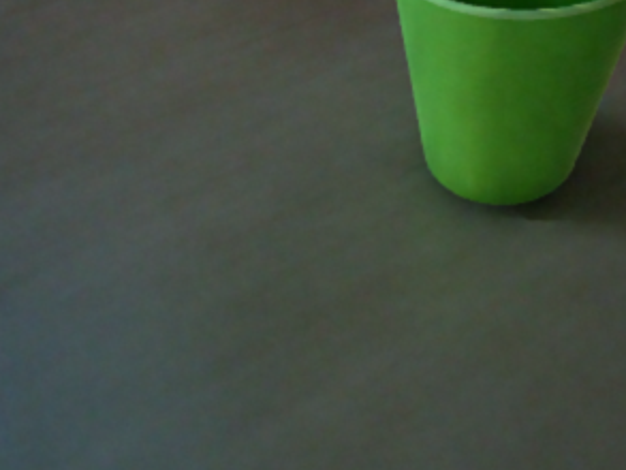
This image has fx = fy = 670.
more distant: the green plastic cup near [518, 60] or the spot at [101, 253] - the spot at [101, 253]
more distant: the spot at [58, 458] or the spot at [71, 7] - the spot at [71, 7]
measured depth of the spot at [454, 90] - 19.2 centimeters
estimated 3D distance, the green plastic cup near [518, 60] to the spot at [58, 458] - 16.7 centimeters
the spot at [539, 82] distance from lens - 17.9 centimeters
the spot at [537, 342] distance from viewpoint - 19.3 centimeters
range to the spot at [471, 398] - 18.5 centimeters
